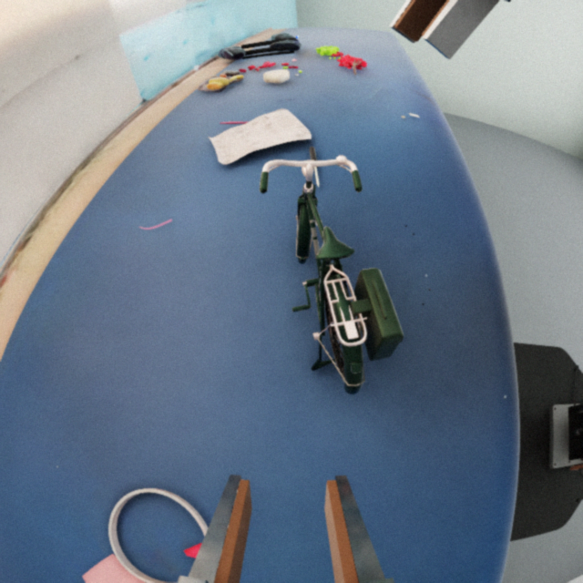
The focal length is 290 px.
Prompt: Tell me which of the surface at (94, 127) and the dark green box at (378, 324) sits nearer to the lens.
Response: the dark green box at (378, 324)

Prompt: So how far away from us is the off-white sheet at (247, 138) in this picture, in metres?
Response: approx. 0.374 metres

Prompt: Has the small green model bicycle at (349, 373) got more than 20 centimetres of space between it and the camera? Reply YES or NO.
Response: NO

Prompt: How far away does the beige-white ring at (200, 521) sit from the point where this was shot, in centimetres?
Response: approx. 14.6 centimetres

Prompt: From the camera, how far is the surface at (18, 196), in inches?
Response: approx. 12.0 inches

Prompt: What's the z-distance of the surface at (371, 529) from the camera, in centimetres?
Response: approx. 14.3 centimetres

